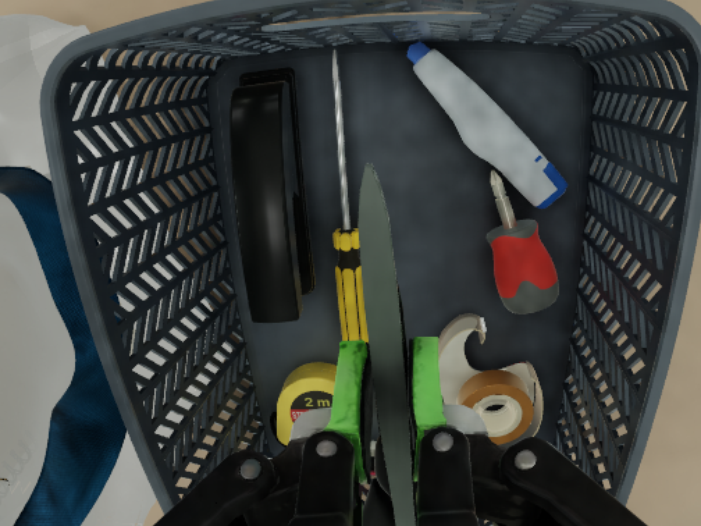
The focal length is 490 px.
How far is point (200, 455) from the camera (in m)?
0.36
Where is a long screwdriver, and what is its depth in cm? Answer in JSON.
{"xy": [355, 304], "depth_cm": 27.4}
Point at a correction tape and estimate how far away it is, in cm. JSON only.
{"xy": [473, 113], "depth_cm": 22.3}
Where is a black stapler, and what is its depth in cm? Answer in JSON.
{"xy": [274, 248], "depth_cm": 22.8}
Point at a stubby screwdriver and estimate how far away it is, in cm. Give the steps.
Position in the image: (509, 242)
Opposite edges: (491, 172), (537, 311)
Size in pixels = sqrt((537 - 491)^2 + (311 - 172)^2) = 146 px
Actual size: about 7.6 cm
Distance from the camera = focal length * actual size / size in pixels = 490 * 7.6 / 146 = 25.5 cm
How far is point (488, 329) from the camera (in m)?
0.30
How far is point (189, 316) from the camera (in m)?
0.24
